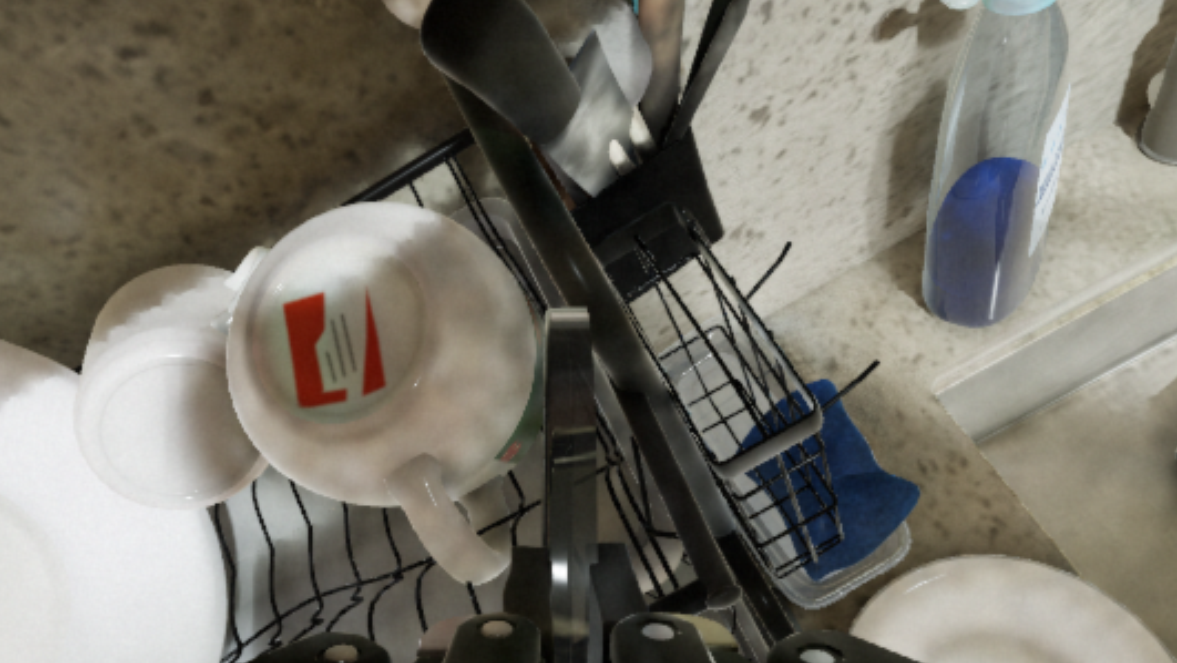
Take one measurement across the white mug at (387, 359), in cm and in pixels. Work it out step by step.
Actual span ≈ 12.4 cm
Opposite edges: (250, 276), (530, 445)
Apparent span = √((530 - 250)² + (445 - 276)²) = 327 px
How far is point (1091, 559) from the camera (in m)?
0.639
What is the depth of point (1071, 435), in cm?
68.4
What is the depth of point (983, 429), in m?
0.693
